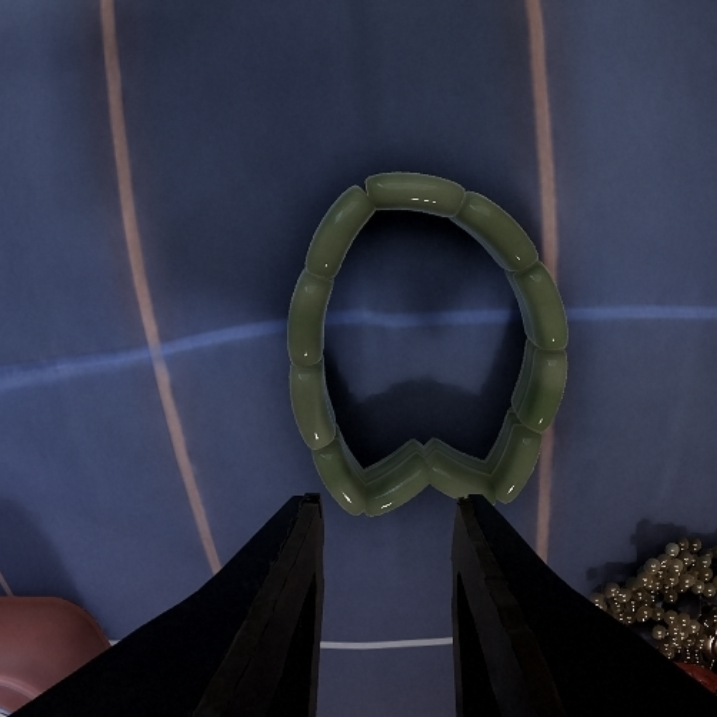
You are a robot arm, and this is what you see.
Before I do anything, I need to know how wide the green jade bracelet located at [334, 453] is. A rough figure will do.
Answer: 5 centimetres
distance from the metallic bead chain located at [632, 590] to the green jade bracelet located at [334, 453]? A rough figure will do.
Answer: 10 centimetres
